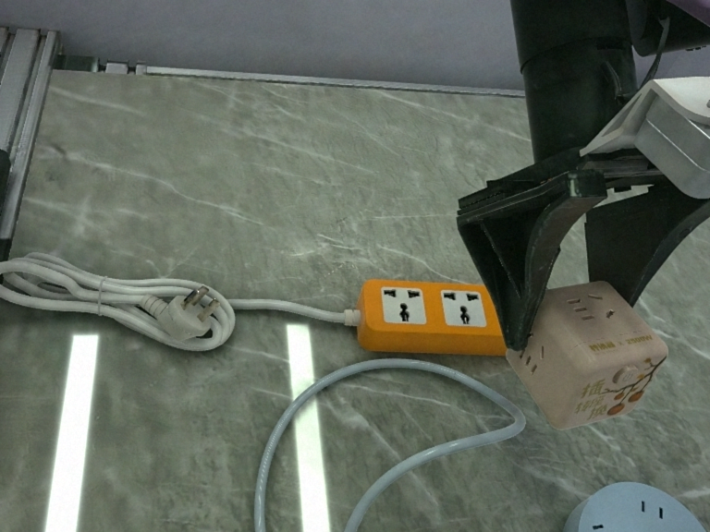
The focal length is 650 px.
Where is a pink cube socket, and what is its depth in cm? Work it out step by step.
Pixel: (606, 351)
Edges: (534, 400), (632, 308)
Size in the image = √((632 - 534)² + (400 - 308)²) = 134 px
Real size ≈ 7.3 cm
Depth = focal length × real size / size in the image = 650 × 7.3 / 134 = 35.4 cm
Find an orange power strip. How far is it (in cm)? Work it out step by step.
Pixel: (449, 316)
Edges: (424, 352), (428, 282)
Size in the image = √((428 - 424)² + (352 - 282)²) = 70 px
Real size ≈ 5.7 cm
Depth = focal length × real size / size in the image = 650 × 5.7 / 70 = 52.9 cm
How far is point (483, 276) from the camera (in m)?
0.371
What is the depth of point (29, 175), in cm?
56.8
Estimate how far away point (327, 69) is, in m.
0.779
